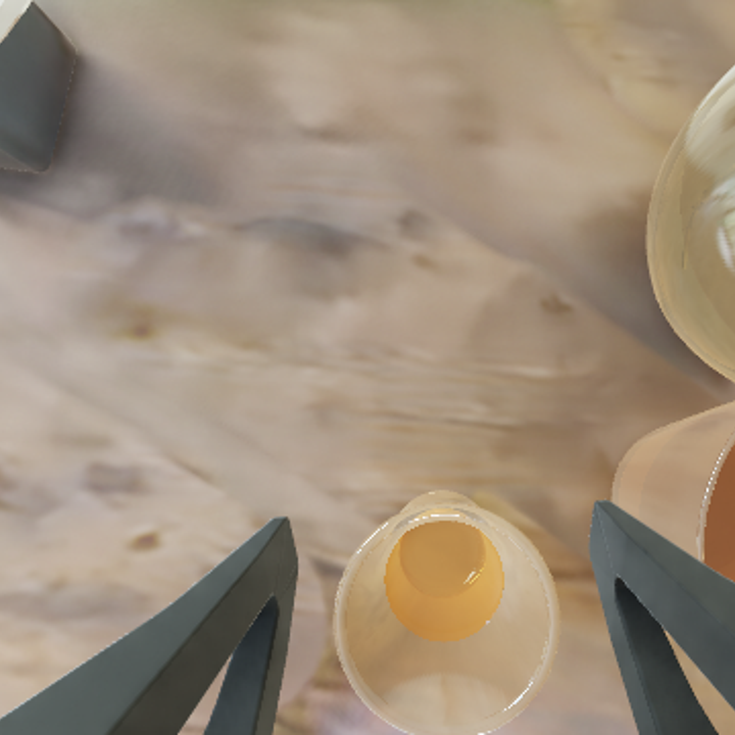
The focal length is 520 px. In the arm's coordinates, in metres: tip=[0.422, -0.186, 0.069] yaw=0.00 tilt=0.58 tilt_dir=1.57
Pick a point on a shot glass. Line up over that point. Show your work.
Shot glass: pixel (446, 625)
Where the gripper would land: (441, 519)
Gap right in the image: about 0.000 m
Gap up in the image: about -0.028 m
Image right, in the arm's axes = (cos(yaw), sin(yaw)) = (cos(0.00), sin(0.00)) = (1.000, 0.000)
Image up, in the arm's axes = (-sin(yaw), cos(yaw)) = (0.000, 1.000)
Move = gap right * image right + gap up * image up = 0.000 * (1.000, 0.000) + (-0.028) * (0.000, 1.000) = (0.000, -0.028) m
New position = tip + move = (0.422, -0.186) + (0.000, -0.028) = (0.422, -0.214) m
Distance to move = sqrt(0.000^2 + (-0.028)^2) = 0.028 m
Lined up already (within 0.02 m)? 0.028 >= 0.02, so no
